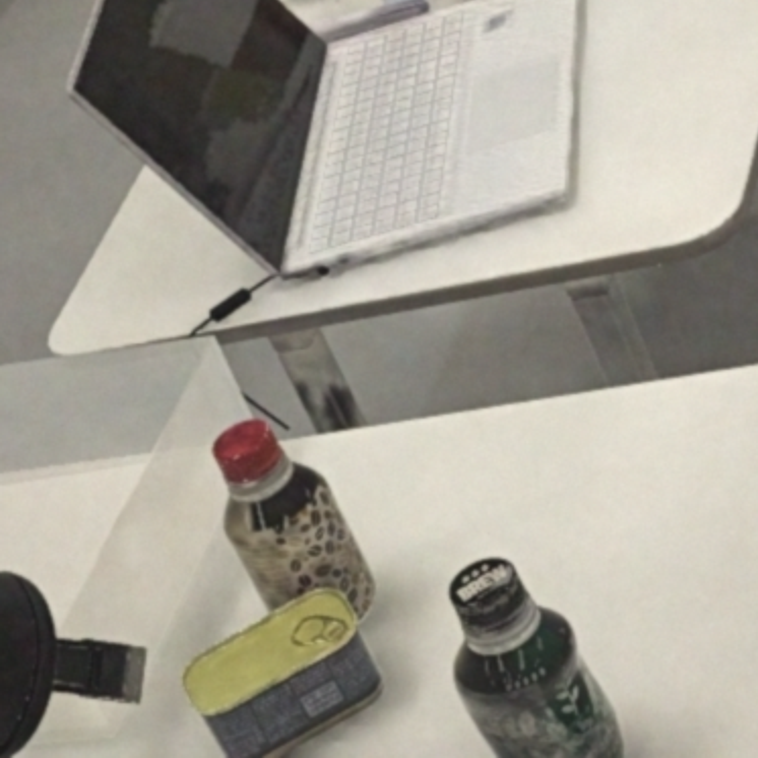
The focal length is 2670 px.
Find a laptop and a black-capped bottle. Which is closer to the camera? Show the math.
Laptop: pixel (313, 124), depth ≈ 228.3 cm
Black-capped bottle: pixel (541, 677), depth ≈ 130.7 cm
Depths: 130.7 < 228.3
Answer: black-capped bottle
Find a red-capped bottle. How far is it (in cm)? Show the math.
Pixel: (265, 523)
Edges: (247, 575), (347, 522)
Size in pixels = √((347 - 247)² + (575 - 522)²) = 113 px
True size ≈ 6.4 cm
Distance = focal length · true size / size in pixels = 2670 · 6.4 / 113 = 151.2 cm
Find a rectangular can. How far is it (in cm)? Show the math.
Pixel: (311, 659)
Edges: (205, 723), (363, 636)
Size in pixels = √((363 - 205)² + (723 - 636)²) = 180 px
True size ≈ 9.7 cm
Distance = focal length · true size / size in pixels = 2670 · 9.7 / 180 = 143.9 cm
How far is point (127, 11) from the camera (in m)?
2.148
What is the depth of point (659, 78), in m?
2.165
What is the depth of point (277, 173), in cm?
218.8
